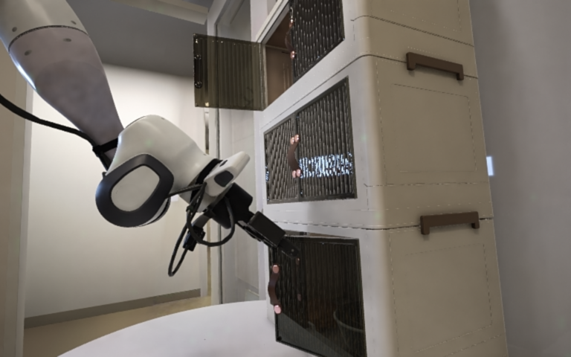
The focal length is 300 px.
Question: Estimate depth: pixel (430,157).
1. 19.3 in
2. 36.6 in
Answer: 1.

Question: What's the range from the camera to pixel (278,108)?
1. 50.2 in
2. 29.4 in
3. 17.2 in
Answer: 2.

Question: Depth ordering question: pixel (136,196) in front of pixel (453,139) relative to the camera?
1. No
2. Yes
Answer: 2.

Question: Estimate the distance between the camera and pixel (229,219).
1. 8.5 in
2. 12.9 in
3. 19.6 in
Answer: 3.

